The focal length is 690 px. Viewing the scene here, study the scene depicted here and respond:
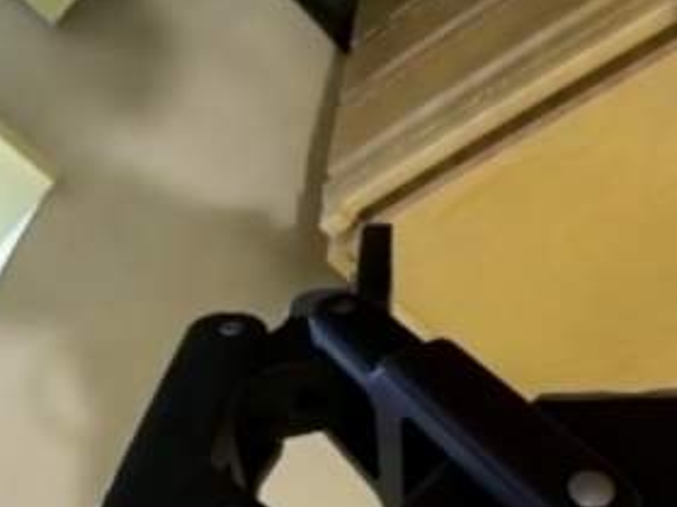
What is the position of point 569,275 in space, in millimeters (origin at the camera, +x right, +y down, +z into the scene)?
(208, 20, 603)

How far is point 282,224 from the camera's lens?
0.782 m

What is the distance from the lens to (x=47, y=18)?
603 mm

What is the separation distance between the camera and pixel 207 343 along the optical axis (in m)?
0.110

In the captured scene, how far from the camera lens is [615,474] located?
7.1 centimetres

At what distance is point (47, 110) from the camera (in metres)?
0.572

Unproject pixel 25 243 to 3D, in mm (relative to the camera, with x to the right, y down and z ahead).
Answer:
(-240, -8, 497)

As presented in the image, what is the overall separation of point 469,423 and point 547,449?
10mm

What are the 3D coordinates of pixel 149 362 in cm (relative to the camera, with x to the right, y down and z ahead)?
(-15.3, 8.7, 54.2)

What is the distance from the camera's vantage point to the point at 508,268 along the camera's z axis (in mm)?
603

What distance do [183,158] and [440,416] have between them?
645 mm

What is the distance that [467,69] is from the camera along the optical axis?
605 mm

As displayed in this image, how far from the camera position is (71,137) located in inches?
22.95

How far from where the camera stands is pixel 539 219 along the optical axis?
1.846 ft
